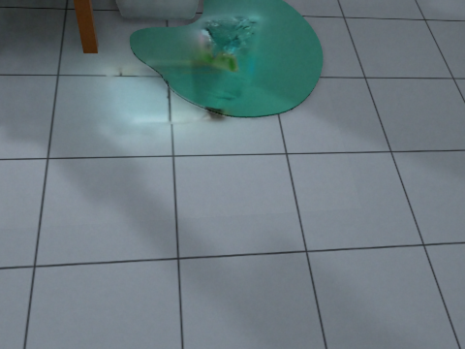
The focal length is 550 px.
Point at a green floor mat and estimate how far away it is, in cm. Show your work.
Pixel: (226, 70)
Edge pixels: (137, 59), (323, 59)
Size in the image = 323 − 137 = 186 px
True size ≈ 56.8 cm
Depth = focal length × true size ÷ size in the image = 550 × 56.8 ÷ 186 = 168.0 cm
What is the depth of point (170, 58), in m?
1.630
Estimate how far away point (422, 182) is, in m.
1.482
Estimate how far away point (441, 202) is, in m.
1.450
